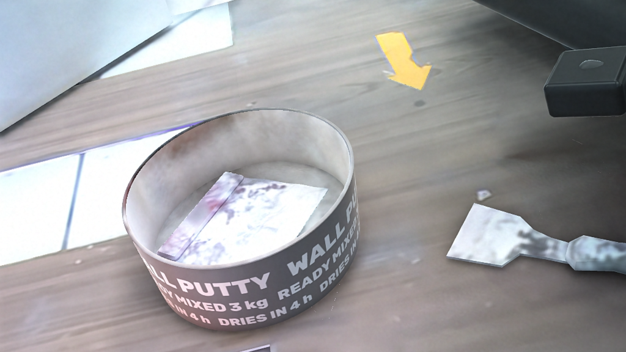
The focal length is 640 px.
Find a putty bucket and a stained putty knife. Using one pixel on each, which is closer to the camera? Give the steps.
Putty bucket: at (168, 181), depth ≈ 53.6 cm
Stained putty knife: at (499, 248), depth ≈ 46.6 cm
Compare the depths: 46.6 < 53.6
Closer to the camera: stained putty knife
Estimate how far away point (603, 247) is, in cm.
43.4
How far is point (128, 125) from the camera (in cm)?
70.4
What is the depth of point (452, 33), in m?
0.717
